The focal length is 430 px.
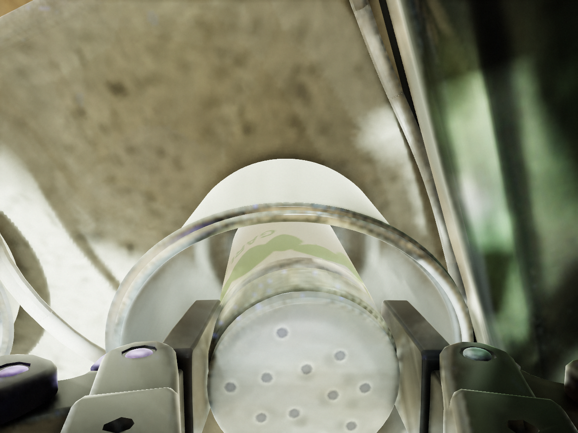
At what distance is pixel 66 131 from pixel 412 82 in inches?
5.34

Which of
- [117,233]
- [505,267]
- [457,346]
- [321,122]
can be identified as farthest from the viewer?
[117,233]

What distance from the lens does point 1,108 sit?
169mm

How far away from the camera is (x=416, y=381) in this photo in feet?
0.275

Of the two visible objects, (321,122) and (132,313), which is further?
(321,122)

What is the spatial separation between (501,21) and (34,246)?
207mm

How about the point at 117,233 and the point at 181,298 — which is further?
the point at 117,233

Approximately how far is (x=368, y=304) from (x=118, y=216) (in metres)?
0.135

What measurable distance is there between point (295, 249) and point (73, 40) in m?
0.118

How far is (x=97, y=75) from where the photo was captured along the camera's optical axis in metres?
0.163

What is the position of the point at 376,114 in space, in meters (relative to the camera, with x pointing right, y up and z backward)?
(0.035, 0.041, -0.171)

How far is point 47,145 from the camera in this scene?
17.6cm

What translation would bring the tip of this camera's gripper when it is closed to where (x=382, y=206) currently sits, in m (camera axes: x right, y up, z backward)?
(0.039, 0.037, -0.071)

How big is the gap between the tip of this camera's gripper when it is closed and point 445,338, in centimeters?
4.5

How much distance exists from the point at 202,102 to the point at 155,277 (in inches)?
2.86

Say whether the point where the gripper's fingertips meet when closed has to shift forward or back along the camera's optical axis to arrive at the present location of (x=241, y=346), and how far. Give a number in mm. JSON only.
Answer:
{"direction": "back", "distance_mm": 28}

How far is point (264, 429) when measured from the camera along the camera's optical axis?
0.097 m

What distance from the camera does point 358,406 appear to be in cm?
9.7

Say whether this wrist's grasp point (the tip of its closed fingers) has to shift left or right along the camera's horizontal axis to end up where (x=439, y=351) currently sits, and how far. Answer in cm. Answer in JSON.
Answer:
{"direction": "right", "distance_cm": 2.5}

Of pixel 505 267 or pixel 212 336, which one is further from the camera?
pixel 505 267

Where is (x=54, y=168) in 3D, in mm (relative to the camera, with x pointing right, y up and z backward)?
(-100, 21, -181)

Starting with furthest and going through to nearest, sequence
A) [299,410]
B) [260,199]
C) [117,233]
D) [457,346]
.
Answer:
[117,233]
[260,199]
[299,410]
[457,346]

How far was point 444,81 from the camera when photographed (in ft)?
0.404

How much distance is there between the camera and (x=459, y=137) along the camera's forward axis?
0.131m

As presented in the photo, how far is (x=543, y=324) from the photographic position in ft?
0.558

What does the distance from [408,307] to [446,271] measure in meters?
0.014

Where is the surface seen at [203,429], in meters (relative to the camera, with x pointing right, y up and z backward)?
(-0.029, -0.074, -0.147)
